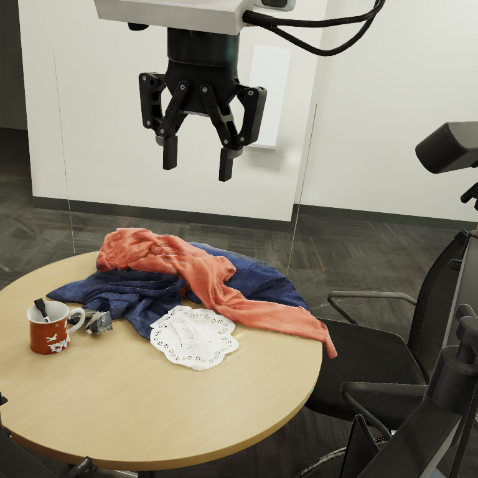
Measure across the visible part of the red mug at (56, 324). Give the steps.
Physical size ≈ 12.2 cm
Edge pixels: (54, 301), (59, 351)
Size in the image = √((59 - 54)² + (351 - 301)²) = 50 px
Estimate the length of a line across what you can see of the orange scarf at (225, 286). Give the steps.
Physical size ≈ 72.7 cm
Edge pixels: (103, 241), (326, 324)
Size in the image = √((326 - 103)² + (324 - 241)²) = 238 px
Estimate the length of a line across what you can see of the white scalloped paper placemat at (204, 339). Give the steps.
Physical size ≈ 22.8 cm
Edge pixels: (151, 331), (238, 345)
Size in the image = √((238 - 151)² + (345 - 331)²) = 88 px
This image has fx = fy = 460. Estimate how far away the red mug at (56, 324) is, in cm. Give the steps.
Depth = focal length × physical size / size in the image = 460 × 12.2 / 50 = 112.2 cm
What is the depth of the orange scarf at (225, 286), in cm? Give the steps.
Depth = focal length × physical size / size in the image = 460 × 72.7 / 238 = 140.5 cm
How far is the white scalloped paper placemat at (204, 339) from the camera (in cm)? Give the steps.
Depth = focal length × physical size / size in the image = 460 × 22.8 / 88 = 119.2 cm
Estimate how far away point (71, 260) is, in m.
1.499
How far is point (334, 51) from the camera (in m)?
0.424
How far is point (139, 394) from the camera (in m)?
1.004
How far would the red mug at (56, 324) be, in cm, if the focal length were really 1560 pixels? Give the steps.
Depth = focal length × physical size / size in the image = 1560 × 12.2 / 50 = 380.6 cm
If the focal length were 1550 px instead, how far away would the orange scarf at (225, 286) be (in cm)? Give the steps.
Depth = focal length × physical size / size in the image = 1550 × 72.7 / 238 = 473.5 cm
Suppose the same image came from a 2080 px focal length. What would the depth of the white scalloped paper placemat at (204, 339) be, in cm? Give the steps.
Depth = focal length × physical size / size in the image = 2080 × 22.8 / 88 = 538.9 cm
